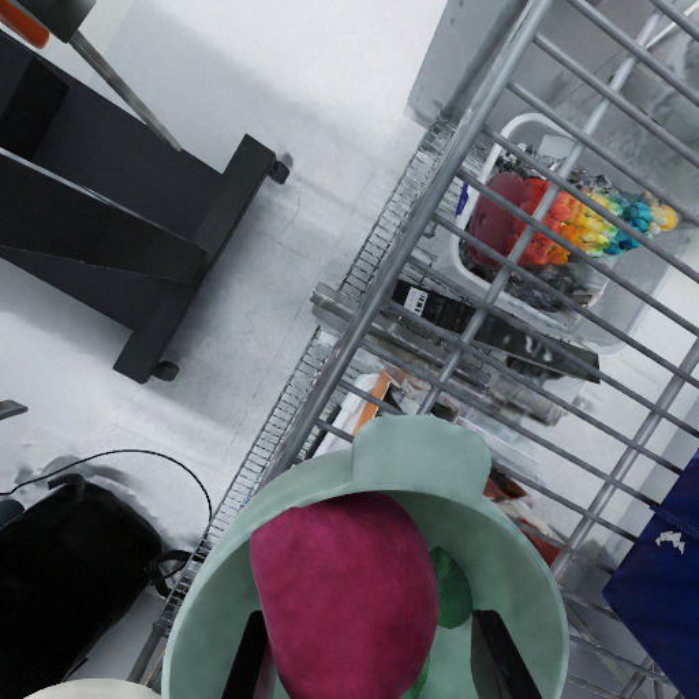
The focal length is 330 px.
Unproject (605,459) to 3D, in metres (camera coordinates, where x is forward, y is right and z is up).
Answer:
(0.982, 0.771, -0.331)

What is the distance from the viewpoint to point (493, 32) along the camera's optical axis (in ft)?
1.536

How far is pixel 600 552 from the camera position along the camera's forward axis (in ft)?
3.349

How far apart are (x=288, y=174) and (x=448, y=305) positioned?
498mm

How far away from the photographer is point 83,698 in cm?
13.4

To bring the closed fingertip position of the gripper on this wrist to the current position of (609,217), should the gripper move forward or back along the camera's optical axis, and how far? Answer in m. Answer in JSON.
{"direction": "forward", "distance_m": 0.039}

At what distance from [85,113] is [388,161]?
2.160ft

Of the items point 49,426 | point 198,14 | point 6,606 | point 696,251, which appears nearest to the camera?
point 6,606

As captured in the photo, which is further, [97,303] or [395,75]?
[395,75]

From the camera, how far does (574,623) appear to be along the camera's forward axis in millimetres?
990

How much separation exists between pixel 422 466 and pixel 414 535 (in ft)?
0.105

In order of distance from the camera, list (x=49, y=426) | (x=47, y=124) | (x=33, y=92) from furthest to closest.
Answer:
(x=49, y=426), (x=47, y=124), (x=33, y=92)

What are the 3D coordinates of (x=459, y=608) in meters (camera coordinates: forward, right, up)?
(0.137, 0.046, -0.109)

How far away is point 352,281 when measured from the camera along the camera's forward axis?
0.850 metres

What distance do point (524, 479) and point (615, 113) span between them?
3.770 ft

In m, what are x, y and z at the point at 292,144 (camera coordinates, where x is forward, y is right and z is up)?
(0.795, -0.138, 0.501)

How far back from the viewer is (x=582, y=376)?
643 mm

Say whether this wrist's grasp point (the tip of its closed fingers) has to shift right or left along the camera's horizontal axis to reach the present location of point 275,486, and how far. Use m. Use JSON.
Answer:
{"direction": "left", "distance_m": 0.030}

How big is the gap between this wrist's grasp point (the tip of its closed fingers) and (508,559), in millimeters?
55

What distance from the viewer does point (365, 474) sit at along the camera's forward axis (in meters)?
0.085

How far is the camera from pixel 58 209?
0.331 metres

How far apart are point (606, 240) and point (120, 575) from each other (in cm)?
118.6

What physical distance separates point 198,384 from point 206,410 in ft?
0.238

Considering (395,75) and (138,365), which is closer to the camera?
(138,365)

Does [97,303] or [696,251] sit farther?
[696,251]

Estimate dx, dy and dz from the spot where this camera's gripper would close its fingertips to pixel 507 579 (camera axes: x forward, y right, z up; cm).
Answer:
(2.2, 5.2, -0.2)

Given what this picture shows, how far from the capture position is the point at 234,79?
76.6 cm
